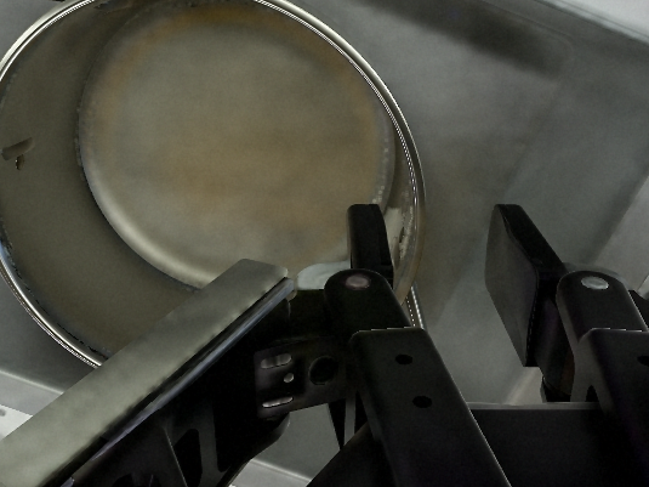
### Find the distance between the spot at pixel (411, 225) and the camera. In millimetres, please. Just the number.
197

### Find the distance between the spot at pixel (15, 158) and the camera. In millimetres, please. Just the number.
211

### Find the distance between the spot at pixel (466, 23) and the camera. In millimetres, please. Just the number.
226

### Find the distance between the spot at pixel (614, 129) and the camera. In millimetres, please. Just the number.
193

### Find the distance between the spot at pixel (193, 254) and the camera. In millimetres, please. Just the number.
268

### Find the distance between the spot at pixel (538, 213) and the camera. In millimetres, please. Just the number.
221

